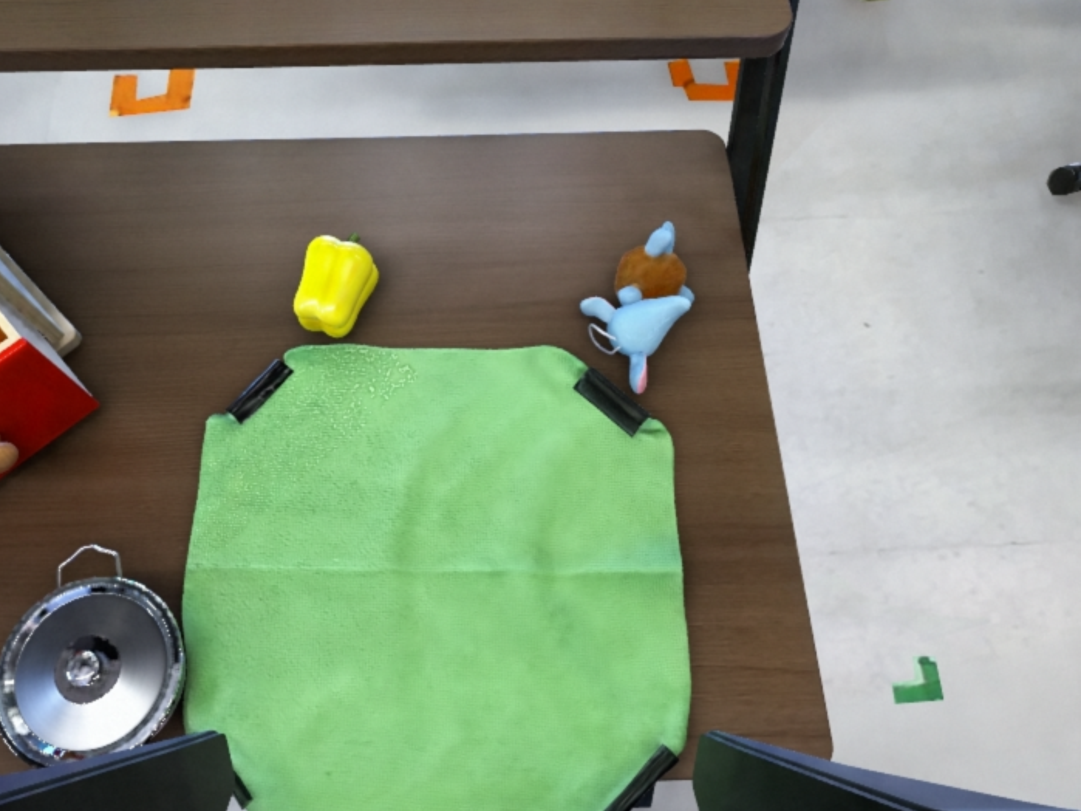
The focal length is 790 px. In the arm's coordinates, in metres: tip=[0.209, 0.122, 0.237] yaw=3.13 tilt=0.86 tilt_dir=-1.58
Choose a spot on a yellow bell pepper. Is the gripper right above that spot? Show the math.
Yellow bell pepper: pixel (336, 280)
Where the gripper would land: (476, 753)
Error right in the picture ≈ -0.090 m
Error up in the picture ≈ 0.277 m
Picture right, in the arm's axes = (cos(yaw), sin(yaw)) = (cos(3.13), sin(3.13)) = (-1.000, 0.012)
Picture up, in the arm's axes = (-sin(yaw), cos(yaw)) = (-0.012, -1.000)
Move = error right × picture right + error up × picture up = -0.090 × (-1.000, 0.012) + 0.277 × (-0.012, -1.000) = (0.087, -0.278) m
Target = tip + move = (0.209, 0.122) + (0.087, -0.278) = (0.296, -0.156) m
Length of the move = √(0.087² + (-0.278)²) = 0.291 m
Lined up (within 0.02 m)? 0.291 ≥ 0.02, so no
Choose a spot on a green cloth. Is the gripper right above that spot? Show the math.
Green cloth: pixel (402, 683)
Where the gripper would land: (476, 753)
Error right in the picture ≈ -0.041 m
Error up in the picture ≈ 0.037 m
Picture right, in the arm's axes = (cos(yaw), sin(yaw)) = (cos(3.13), sin(3.13)) = (-1.000, 0.012)
Picture up, in the arm's axes = (-sin(yaw), cos(yaw)) = (-0.012, -1.000)
Move = error right × picture right + error up × picture up = -0.041 × (-1.000, 0.012) + 0.037 × (-0.012, -1.000) = (0.041, -0.037) m
Target = tip + move = (0.209, 0.122) + (0.041, -0.037) = (0.250, 0.085) m
Length of the move = √(0.041² + (-0.037)²) = 0.055 m
Lined up (within 0.02 m)? 0.055 ≥ 0.02, so no
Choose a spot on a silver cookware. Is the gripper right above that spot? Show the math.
Silver cookware: pixel (109, 678)
Where the gripper would land: (476, 753)
Error right in the picture ≈ -0.192 m
Error up in the picture ≈ 0.036 m
Picture right, in the arm's axes = (cos(yaw), sin(yaw)) = (cos(3.13), sin(3.13)) = (-1.000, 0.012)
Picture up, in the arm's axes = (-sin(yaw), cos(yaw)) = (-0.012, -1.000)
Move = error right × picture right + error up × picture up = -0.192 × (-1.000, 0.012) + 0.036 × (-0.012, -1.000) = (0.192, -0.038) m
Target = tip + move = (0.209, 0.122) + (0.192, -0.038) = (0.401, 0.084) m
Length of the move = √(0.192² + (-0.038)²) = 0.196 m
Lined up (within 0.02 m)? 0.196 ≥ 0.02, so no
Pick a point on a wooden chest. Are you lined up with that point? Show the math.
Wooden chest: pixel (37, 392)
Where the gripper would land: (476, 753)
Error right in the picture ≈ -0.251 m
Error up in the picture ≈ 0.190 m
Picture right, in the arm's axes = (cos(yaw), sin(yaw)) = (cos(3.13), sin(3.13)) = (-1.000, 0.012)
Picture up, in the arm's axes = (-sin(yaw), cos(yaw)) = (-0.012, -1.000)
Move = error right × picture right + error up × picture up = -0.251 × (-1.000, 0.012) + 0.190 × (-0.012, -1.000) = (0.249, -0.193) m
Target = tip + move = (0.209, 0.122) + (0.249, -0.193) = (0.458, -0.071) m
Length of the move = √(0.249² + (-0.193)²) = 0.315 m
Lined up (within 0.02 m)? 0.315 ≥ 0.02, so no
